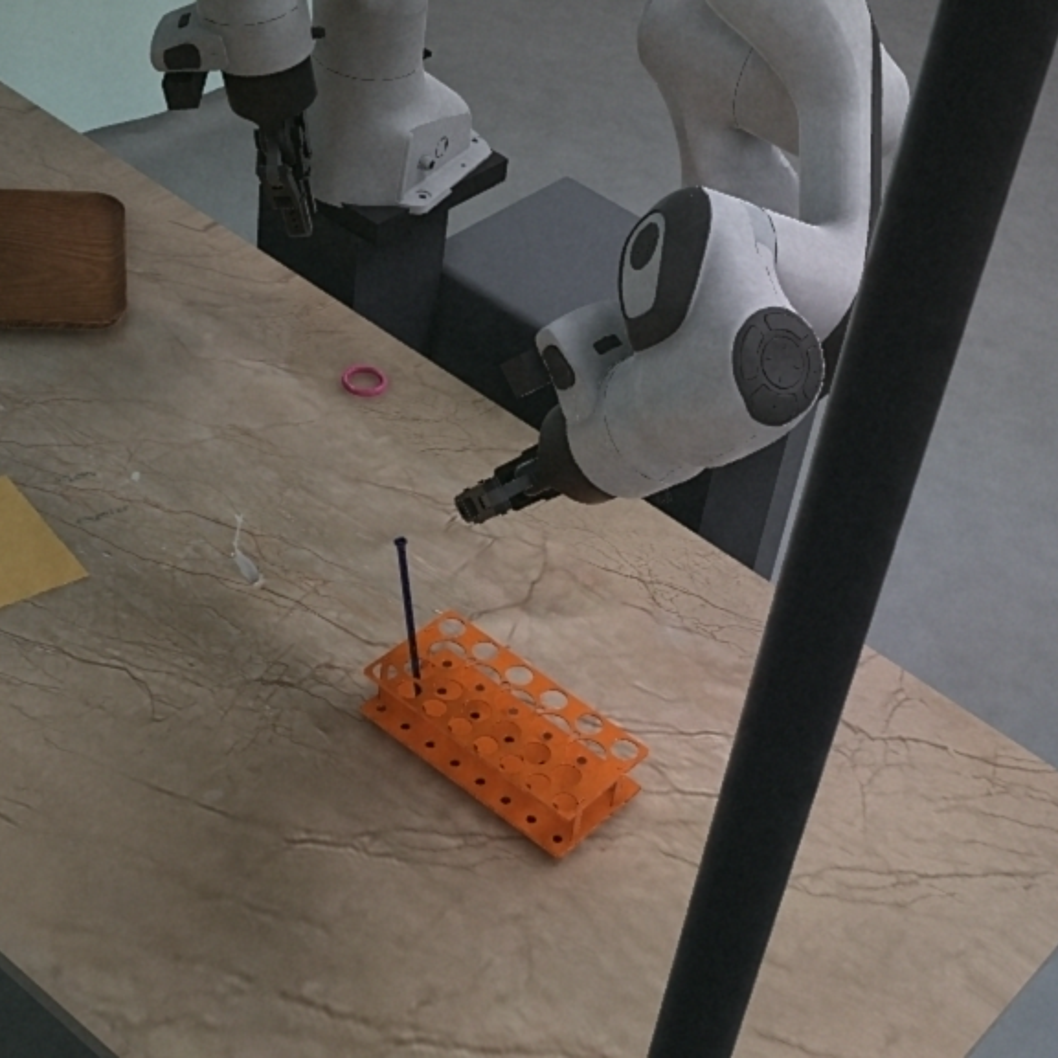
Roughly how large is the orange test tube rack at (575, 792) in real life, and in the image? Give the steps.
Actual size ≈ 21.1 cm
Opposite edges: (394, 648), (613, 811)
Size in pixels = √((613 − 394)² + (811 − 648)²) = 273 px
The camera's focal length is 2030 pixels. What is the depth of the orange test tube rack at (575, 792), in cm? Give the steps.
Distance from the camera = focal length × actual size / size in pixels = 2030 × 21.1 / 273 = 156.9 cm
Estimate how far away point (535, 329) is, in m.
2.160
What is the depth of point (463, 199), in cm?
214.3
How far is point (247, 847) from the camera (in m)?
1.460
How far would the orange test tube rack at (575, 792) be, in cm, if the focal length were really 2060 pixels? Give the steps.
Distance from the camera = focal length × actual size / size in pixels = 2060 × 21.1 / 273 = 159.2 cm
